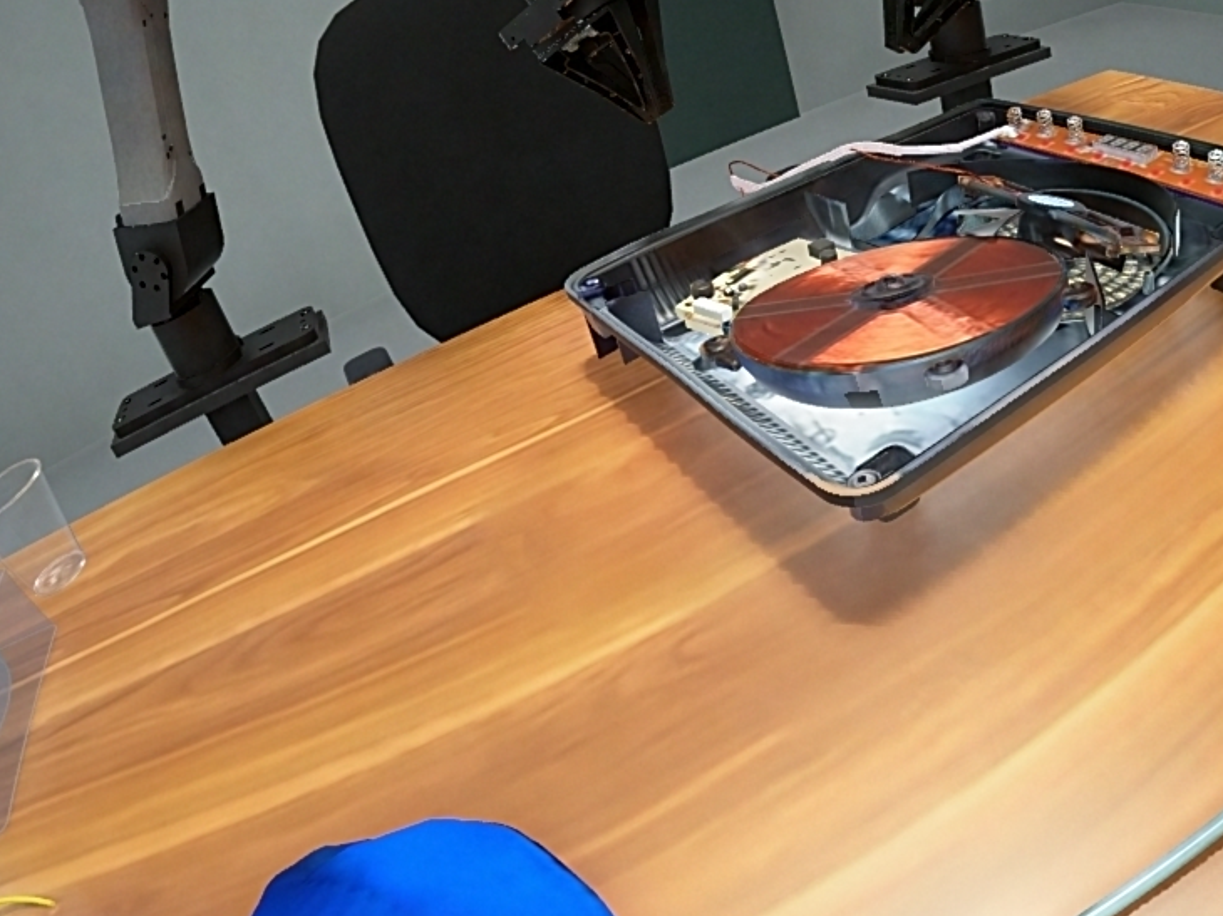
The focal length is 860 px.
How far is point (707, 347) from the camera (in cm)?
39.7
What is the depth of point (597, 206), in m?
1.072
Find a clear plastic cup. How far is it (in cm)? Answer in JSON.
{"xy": [34, 519], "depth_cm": 41.4}
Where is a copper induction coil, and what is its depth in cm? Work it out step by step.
Location: (825, 320)
Edges: (727, 368), (1068, 283)
Span in pixels = sqrt((1068 - 727)^2 + (368 - 283)^2) = 351 px
Real span ≈ 15.3 cm
Depth = focal length * real span / span in pixels = 860 * 15.3 / 351 = 37.5 cm
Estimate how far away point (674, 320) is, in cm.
48.9
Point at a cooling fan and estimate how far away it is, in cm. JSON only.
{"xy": [1064, 218], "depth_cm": 40.2}
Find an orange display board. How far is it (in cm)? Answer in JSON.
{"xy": [1078, 143], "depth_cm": 49.1}
